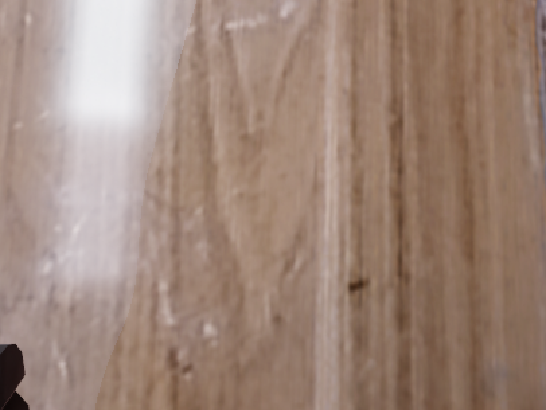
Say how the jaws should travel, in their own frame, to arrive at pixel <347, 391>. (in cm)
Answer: 1.4 cm to the right, then 5.7 cm down, then 8.4 cm forward
